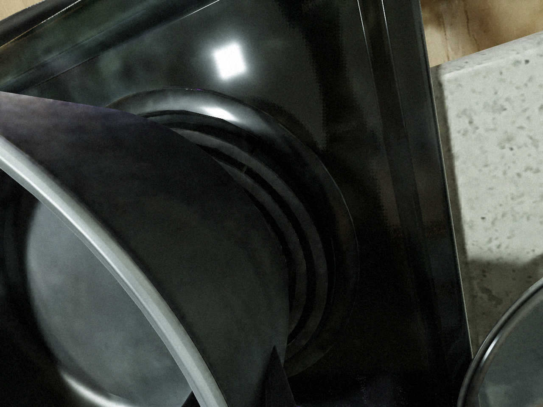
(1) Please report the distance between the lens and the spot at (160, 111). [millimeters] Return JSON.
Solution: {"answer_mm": 172}
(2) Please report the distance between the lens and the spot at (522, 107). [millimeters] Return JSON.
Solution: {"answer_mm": 176}
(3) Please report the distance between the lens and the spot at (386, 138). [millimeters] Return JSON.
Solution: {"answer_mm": 153}
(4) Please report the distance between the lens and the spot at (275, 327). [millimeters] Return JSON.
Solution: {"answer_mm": 95}
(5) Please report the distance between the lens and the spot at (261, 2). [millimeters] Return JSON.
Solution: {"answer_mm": 148}
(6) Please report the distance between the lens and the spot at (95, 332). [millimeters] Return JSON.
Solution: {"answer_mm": 165}
